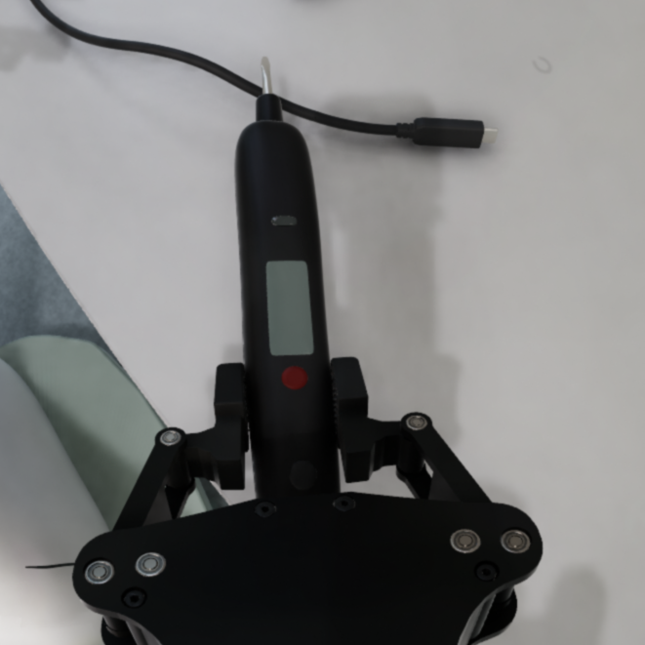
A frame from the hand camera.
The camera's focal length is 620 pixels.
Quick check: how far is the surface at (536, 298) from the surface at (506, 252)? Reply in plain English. Taking depth into account, the surface at (536, 298) and the surface at (506, 252) are 2.2 cm apart.
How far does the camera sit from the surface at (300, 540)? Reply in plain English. The surface at (300, 540) is at a depth of 11.6 cm.
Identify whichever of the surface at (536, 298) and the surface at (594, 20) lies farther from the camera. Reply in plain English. Comparing how far the surface at (536, 298) and the surface at (594, 20) are from the camera, the farther is the surface at (594, 20).
